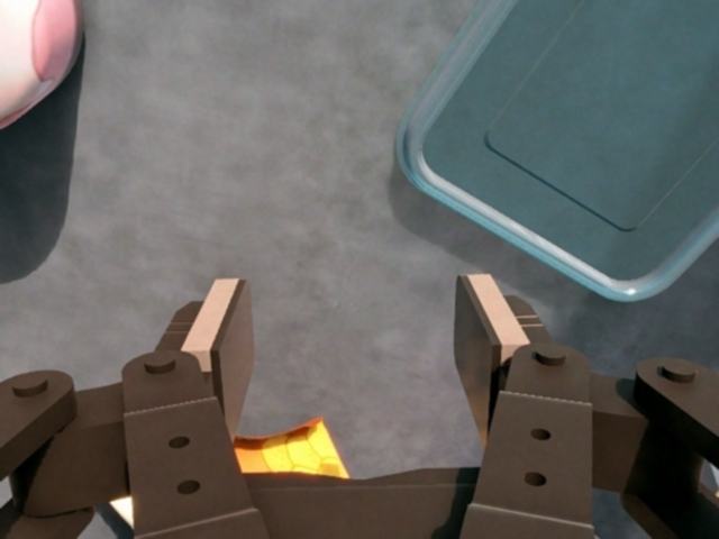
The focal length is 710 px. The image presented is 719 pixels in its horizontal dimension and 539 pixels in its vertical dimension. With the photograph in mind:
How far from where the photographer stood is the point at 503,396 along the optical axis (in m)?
0.10

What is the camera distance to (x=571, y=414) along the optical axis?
0.09 meters

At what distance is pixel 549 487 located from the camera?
3.02 inches

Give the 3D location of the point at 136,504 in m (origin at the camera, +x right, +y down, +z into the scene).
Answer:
(-0.023, 0.025, 0.075)

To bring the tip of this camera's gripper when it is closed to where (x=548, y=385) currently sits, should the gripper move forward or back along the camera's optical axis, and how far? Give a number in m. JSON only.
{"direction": "back", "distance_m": 0.049}

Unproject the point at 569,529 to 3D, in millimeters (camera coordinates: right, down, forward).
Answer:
(20, 25, 67)

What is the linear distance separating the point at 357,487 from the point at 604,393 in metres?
0.05

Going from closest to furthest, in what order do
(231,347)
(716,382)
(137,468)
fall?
(137,468), (716,382), (231,347)

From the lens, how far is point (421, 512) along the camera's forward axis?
8.2 centimetres

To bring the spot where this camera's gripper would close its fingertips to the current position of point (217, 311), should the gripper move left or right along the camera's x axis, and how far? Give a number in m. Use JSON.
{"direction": "left", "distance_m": 0.026}

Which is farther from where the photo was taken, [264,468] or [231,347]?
[264,468]

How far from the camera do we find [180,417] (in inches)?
3.57

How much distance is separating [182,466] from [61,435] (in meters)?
0.04

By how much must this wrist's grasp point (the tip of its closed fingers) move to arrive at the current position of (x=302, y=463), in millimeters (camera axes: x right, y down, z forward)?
(-20, 60, 111)

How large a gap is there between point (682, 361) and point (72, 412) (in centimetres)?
9.4

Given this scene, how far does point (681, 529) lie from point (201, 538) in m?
0.07

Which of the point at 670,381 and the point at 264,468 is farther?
the point at 264,468

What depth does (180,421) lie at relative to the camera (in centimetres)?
9.0

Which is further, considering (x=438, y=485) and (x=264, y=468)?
(x=264, y=468)

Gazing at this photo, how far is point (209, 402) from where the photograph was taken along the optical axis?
9.4cm

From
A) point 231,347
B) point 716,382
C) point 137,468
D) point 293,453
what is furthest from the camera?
point 293,453

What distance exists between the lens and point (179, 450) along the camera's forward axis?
0.275 feet

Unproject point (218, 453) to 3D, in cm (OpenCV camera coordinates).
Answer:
(-1.6, 2.1, 8.3)

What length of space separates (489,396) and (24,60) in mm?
144

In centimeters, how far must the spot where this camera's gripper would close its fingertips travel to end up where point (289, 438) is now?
12.5

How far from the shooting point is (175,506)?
0.07m

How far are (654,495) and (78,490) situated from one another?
0.293 ft
